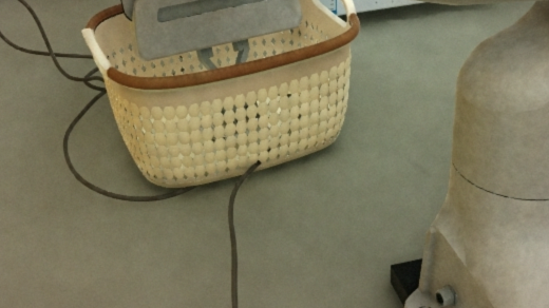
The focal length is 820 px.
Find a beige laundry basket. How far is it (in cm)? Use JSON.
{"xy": [183, 130], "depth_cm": 85.3}
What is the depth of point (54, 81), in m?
1.167
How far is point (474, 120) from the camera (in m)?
0.596
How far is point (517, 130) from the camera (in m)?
0.574
